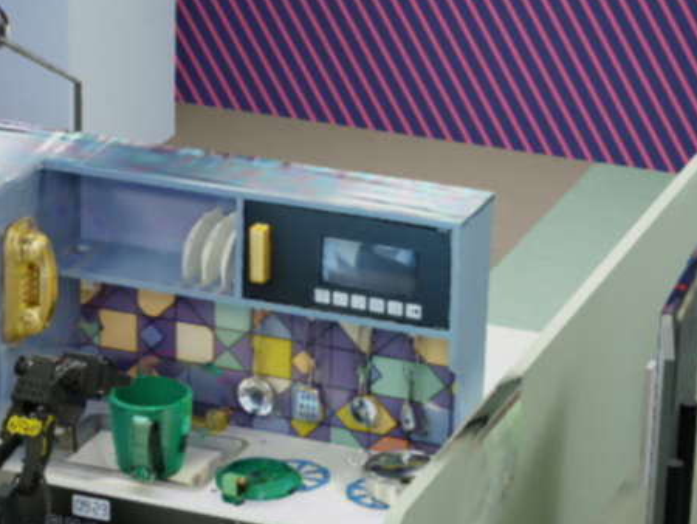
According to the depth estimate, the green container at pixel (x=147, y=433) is 3.47 m from the camera.
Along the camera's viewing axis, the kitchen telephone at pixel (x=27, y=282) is 3.51 m out.
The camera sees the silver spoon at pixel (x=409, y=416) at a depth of 3.57 m.
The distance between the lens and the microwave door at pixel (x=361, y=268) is 3.43 m.
